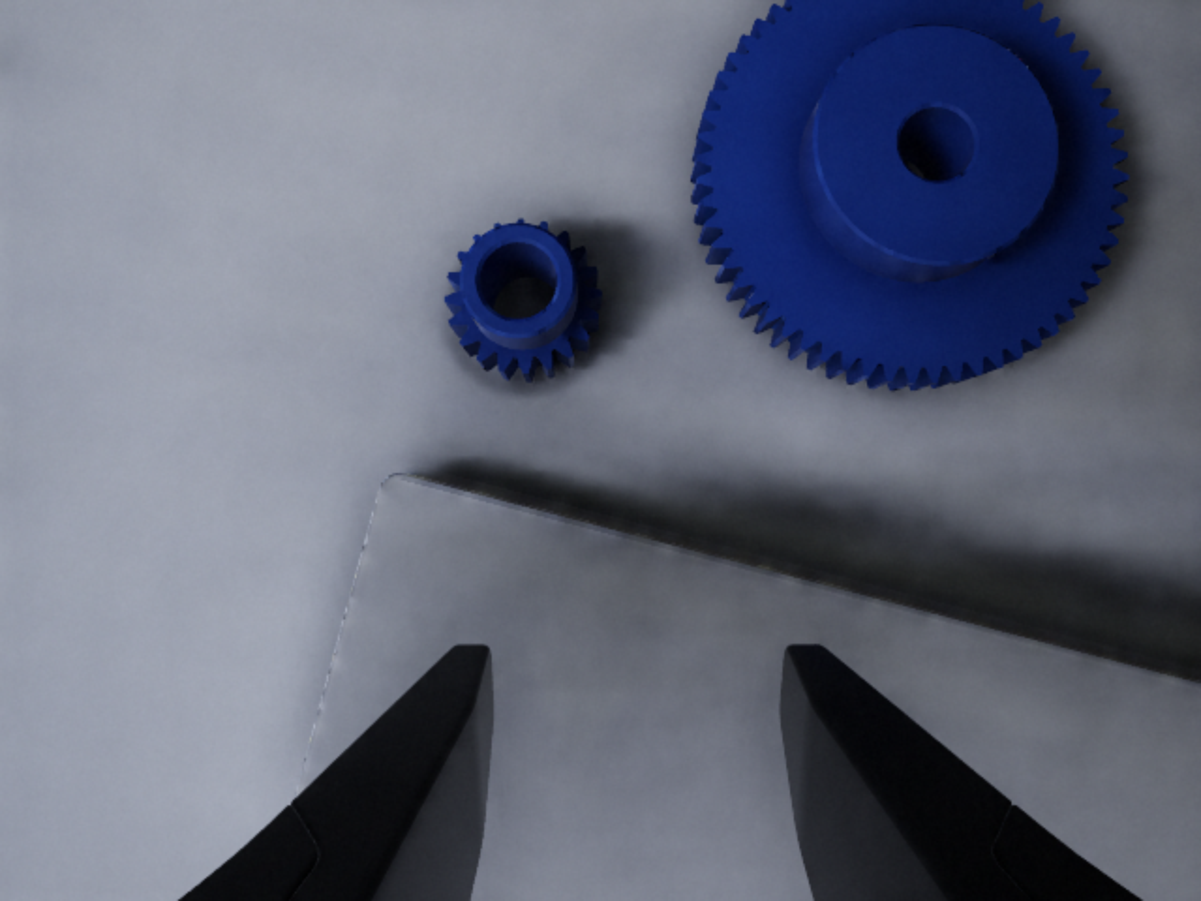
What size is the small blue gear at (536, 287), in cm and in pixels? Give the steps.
True size ≈ 2.3 cm
Edges: (469, 355), (576, 248)
Apparent size = √((576 - 469)² + (355 - 248)²) = 151 px
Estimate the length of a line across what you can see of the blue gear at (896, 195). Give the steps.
True size ≈ 6.3 cm
Edges: (690, 195), (1127, 195)
Apparent size = 1127 - 690 = 437 px
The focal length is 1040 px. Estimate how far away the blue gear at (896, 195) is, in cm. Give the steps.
Depth = focal length × true size / apparent size = 1040 × 6.3 / 437 = 15.0 cm
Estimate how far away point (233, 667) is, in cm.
15.4
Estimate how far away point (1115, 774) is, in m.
0.141
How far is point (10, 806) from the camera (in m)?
0.152
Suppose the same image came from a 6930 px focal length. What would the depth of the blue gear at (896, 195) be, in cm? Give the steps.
Depth = focal length × true size / apparent size = 6930 × 6.3 / 437 = 99.9 cm
